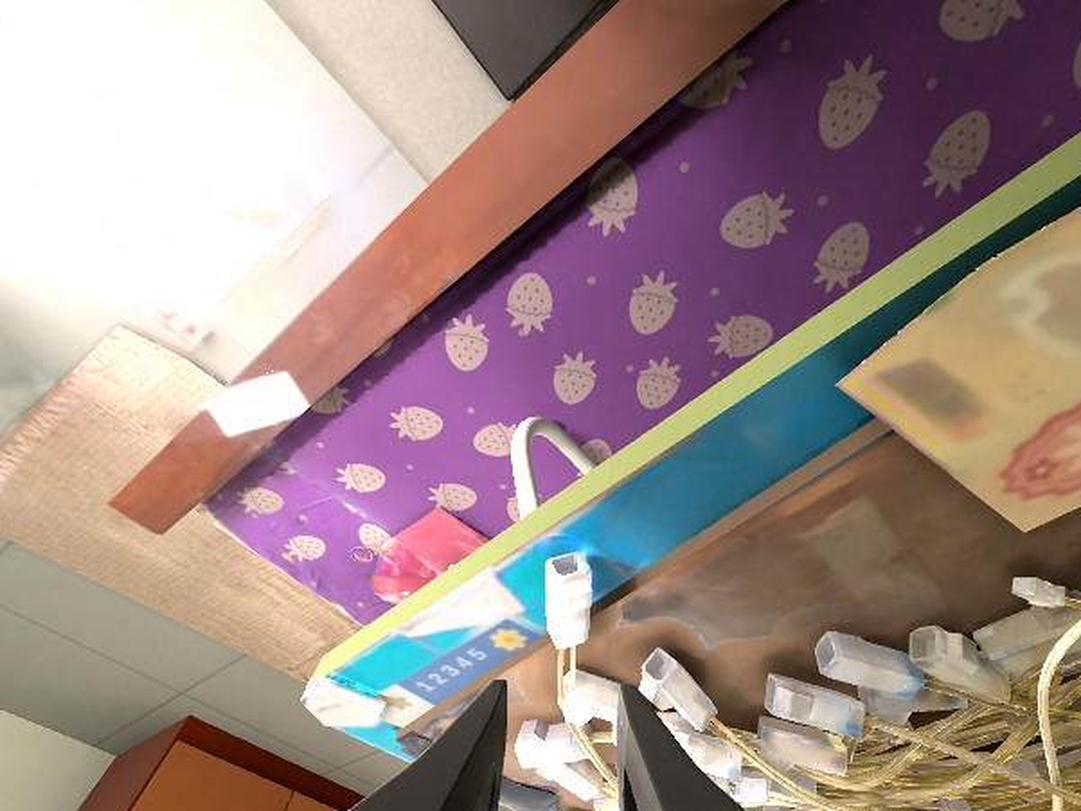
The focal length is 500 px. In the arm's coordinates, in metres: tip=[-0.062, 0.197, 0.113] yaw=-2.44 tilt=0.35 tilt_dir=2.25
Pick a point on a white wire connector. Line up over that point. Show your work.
White wire connector: at (562, 581)
Spot straight below the gripper: (568, 586)
Error right in the picture ≈ -0.002 m
Error up in the picture ≈ 0.001 m
Picture right, in the arm's axes = (cos(yaw), sin(yaw)) = (cos(-2.44), sin(-2.44)) = (-0.764, -0.645)
Picture up, in the arm's axes = (-sin(yaw), cos(yaw)) = (0.645, -0.764)
Move = error right * picture right + error up * picture up = -0.002 * (-0.764, -0.645) + 0.001 * (0.645, -0.764) = (0.002, 0.001) m
Target = tip + move = (-0.062, 0.197) + (0.002, 0.001) = (-0.060, 0.198) m
Distance to move = sqrt(0.002^2 + 0.001^2) = 0.002 m
Lined up before the move (within 0.02 m)? 0.002 < 0.02, so yes
